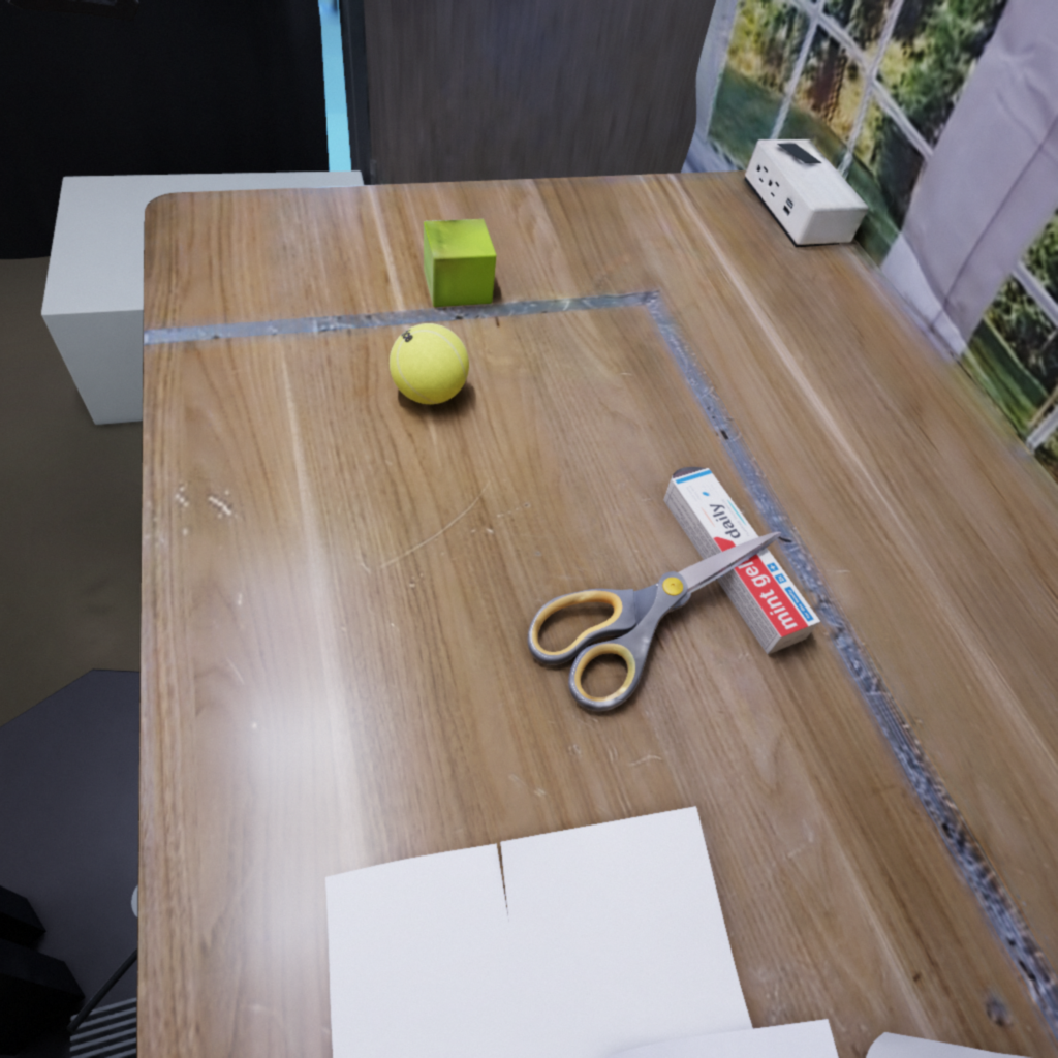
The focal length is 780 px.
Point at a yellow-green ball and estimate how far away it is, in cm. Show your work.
Pixel: (427, 374)
Edge pixels: (429, 323), (429, 403)
Apparent size = 403 − 323 = 80 px
Actual size ≈ 6.3 cm
Depth = focal length × actual size ÷ apparent size = 780 × 6.3 ÷ 80 = 61.4 cm
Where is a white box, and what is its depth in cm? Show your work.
Pixel: (811, 182)
Edge pixels: (757, 141), (845, 242)
Apparent size = √((845 − 757)² + (242 − 141)²) = 134 px
Actual size ≈ 15.6 cm
Depth = focal length × actual size ÷ apparent size = 780 × 15.6 ÷ 134 = 90.8 cm
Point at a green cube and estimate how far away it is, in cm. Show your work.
Pixel: (458, 260)
Edge pixels: (458, 220), (461, 305)
Apparent size = √((461 − 458)² + (305 − 220)²) = 85 px
Actual size ≈ 7.6 cm
Depth = focal length × actual size ÷ apparent size = 780 × 7.6 ÷ 85 = 69.7 cm
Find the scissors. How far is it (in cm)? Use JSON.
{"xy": [632, 619], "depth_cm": 52.7}
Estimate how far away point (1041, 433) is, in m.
0.681
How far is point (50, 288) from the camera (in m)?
1.500
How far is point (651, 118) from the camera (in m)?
2.049
